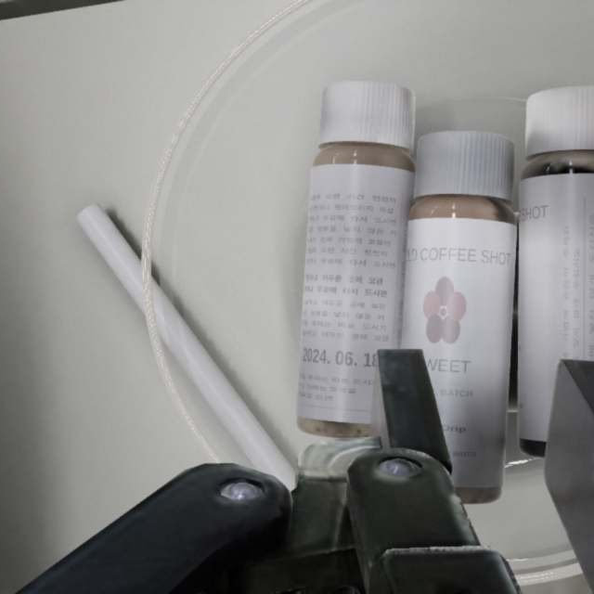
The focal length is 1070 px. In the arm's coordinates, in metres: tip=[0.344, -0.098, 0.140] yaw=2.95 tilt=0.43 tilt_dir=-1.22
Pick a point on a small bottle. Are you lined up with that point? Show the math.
Small bottle: pixel (368, 134)
Spot straight below the gripper: (496, 393)
Offset right in the image ~ -0.030 m
Offset up in the image ~ 0.053 m
Image right, in the arm's axes = (cos(yaw), sin(yaw)) = (cos(2.95), sin(2.95)) = (-0.982, 0.190)
Image up, in the arm's axes = (-sin(yaw), cos(yaw)) = (-0.190, -0.982)
Move = offset right * image right + offset up * image up = -0.030 * (-0.982, 0.190) + 0.053 * (-0.190, -0.982) = (0.019, -0.058) m
New position = tip + move = (0.344, -0.098) + (0.019, -0.058) = (0.363, -0.156) m
Length of the move = sqrt(0.019**2 + (-0.058)**2) = 0.061 m
Lined up (within 0.02 m)? 0.061 >= 0.02, so no
